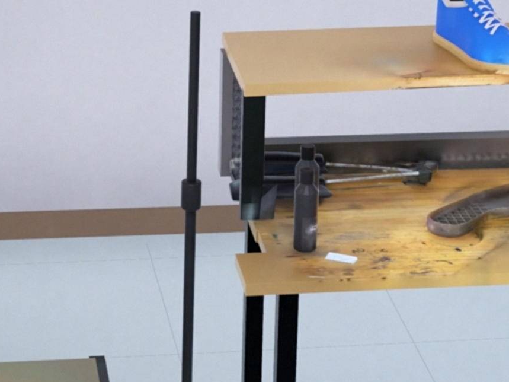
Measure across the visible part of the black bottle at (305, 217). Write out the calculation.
Real size ≈ 12.0 cm
Endpoints: (304, 252), (306, 184)
Size in the image = √((306 - 304)² + (252 - 184)²) = 68 px
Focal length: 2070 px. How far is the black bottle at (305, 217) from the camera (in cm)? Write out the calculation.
Depth = focal length · real size / size in the image = 2070 · 12.0 / 68 = 365.3 cm
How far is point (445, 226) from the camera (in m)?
3.593
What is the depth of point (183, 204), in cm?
319.3
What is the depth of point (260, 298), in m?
3.956
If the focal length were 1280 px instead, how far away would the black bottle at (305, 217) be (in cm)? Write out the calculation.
Depth = focal length · real size / size in the image = 1280 · 12.0 / 68 = 225.9 cm
